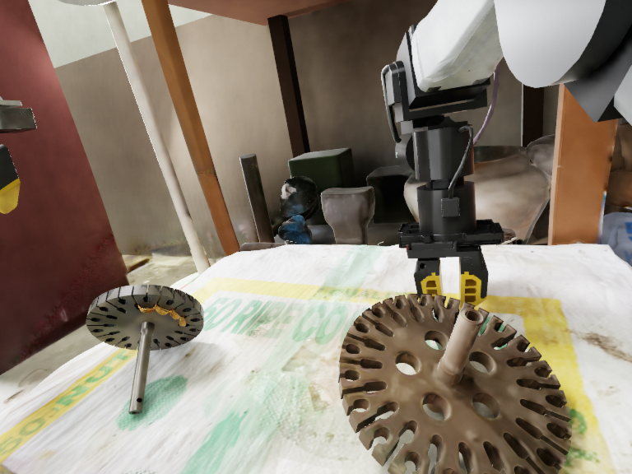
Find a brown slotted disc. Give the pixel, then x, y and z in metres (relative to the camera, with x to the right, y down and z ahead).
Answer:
(542, 432), at (0.158, 0.137, 0.263)

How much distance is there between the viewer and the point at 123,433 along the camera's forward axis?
1.174 ft

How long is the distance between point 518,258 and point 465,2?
0.422m

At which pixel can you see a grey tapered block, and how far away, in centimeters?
[342, 209], 73.0 centimeters

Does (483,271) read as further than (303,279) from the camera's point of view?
No

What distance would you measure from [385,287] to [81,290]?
1.152m

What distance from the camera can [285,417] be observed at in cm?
34.2

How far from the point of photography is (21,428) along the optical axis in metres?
0.388

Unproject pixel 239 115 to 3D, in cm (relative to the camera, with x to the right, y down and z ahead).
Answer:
(-27.6, -44.1, 136.9)

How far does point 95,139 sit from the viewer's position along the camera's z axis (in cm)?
172.0

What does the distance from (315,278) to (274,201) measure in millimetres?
877

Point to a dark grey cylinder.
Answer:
(259, 200)

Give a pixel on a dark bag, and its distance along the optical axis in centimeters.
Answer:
(303,189), 92.2 centimeters

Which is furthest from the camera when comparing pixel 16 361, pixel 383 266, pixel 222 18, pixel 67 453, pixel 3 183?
pixel 222 18

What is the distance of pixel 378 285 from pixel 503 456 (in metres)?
0.311

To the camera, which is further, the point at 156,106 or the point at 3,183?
the point at 156,106

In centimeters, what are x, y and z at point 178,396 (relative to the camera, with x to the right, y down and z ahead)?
(-14.4, 16.7, 39.4)

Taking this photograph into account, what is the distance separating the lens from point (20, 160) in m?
1.103

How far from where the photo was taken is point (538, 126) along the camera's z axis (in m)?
0.958

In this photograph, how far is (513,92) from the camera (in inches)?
39.58

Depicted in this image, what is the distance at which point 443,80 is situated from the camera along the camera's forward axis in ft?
1.000
